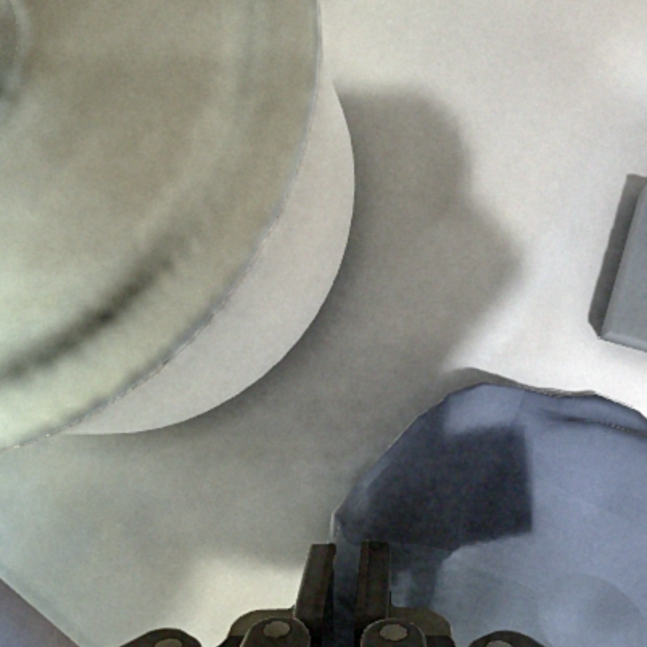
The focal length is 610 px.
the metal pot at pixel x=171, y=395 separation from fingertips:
67 mm
